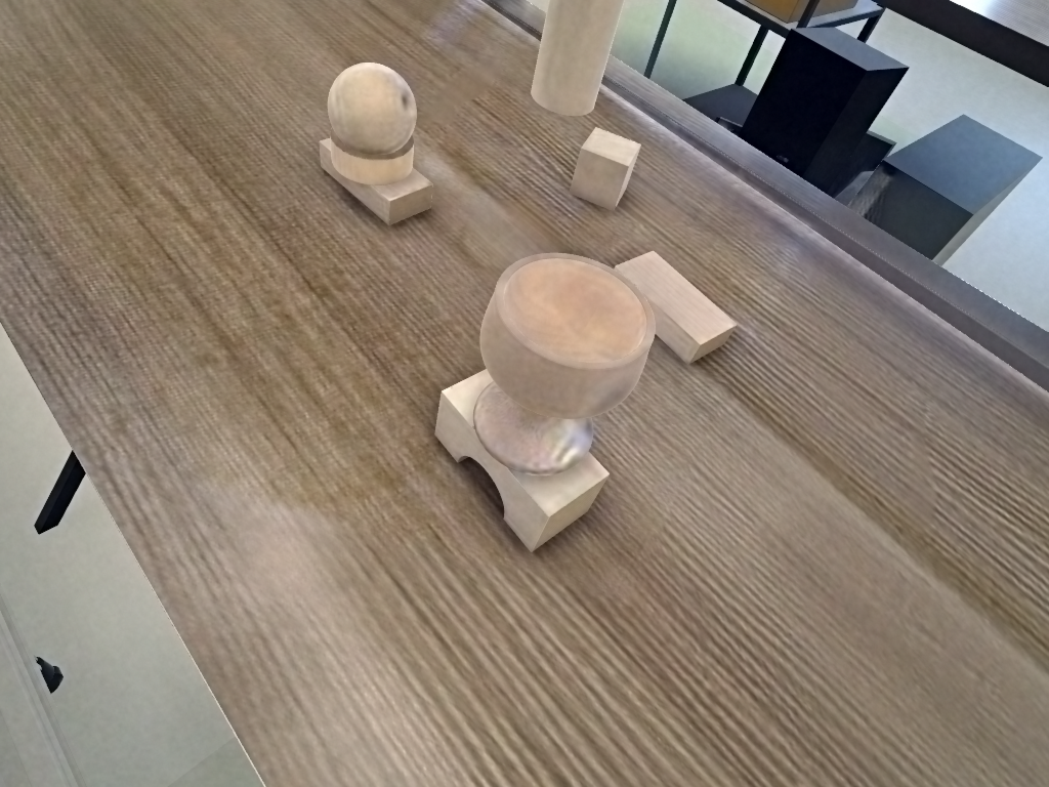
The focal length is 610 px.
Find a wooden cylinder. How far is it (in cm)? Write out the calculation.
Position in the image: (588, 38)
Edge pixels: (539, 46), (607, 60)
Size in pixels = √((607 − 539)² + (60 − 46)²) = 69 px
Physical size ≈ 2.9 cm
Depth = focal length × physical size / size in pixels = 610 × 2.9 / 69 = 25.6 cm
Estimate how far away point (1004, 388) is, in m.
0.335
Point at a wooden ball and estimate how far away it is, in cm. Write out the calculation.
Position in the image: (381, 104)
Edge pixels: (327, 108), (416, 108)
Size in pixels = 416 − 327 = 89 px
Physical size ≈ 4.2 cm
Depth = focal length × physical size / size in pixels = 610 × 4.2 / 89 = 28.8 cm
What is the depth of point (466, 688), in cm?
19.1
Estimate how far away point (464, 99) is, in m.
0.414
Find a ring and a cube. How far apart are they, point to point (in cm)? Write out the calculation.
Ring: at (376, 166), depth ≈ 30.3 cm
Cube: at (599, 163), depth ≈ 34.9 cm
Gap across the image ≈ 11.7 cm
Depth gap = 34.9 − 30.3 = 4.6 cm
Distance = √(gap across the image² + depth gap²) = √(11.7² + 4.6²) = 12.6 cm
